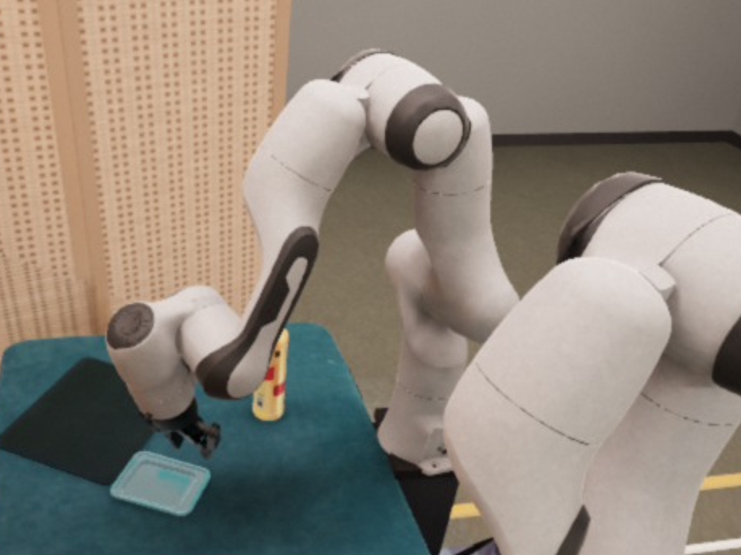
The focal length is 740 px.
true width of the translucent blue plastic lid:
0.14 meters
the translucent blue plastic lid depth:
1.28 meters
